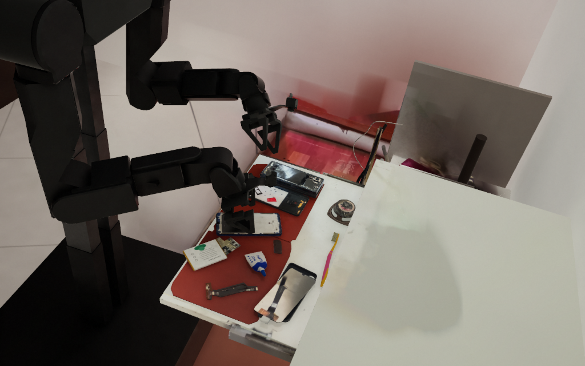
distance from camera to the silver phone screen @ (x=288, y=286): 116 cm.
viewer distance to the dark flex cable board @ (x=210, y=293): 113 cm.
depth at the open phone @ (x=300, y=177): 145 cm.
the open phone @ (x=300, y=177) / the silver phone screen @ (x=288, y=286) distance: 38 cm.
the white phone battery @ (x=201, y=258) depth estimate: 120 cm.
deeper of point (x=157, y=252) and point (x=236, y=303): Point (x=157, y=252).
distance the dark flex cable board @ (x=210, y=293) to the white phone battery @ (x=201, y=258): 10 cm.
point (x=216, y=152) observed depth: 114 cm.
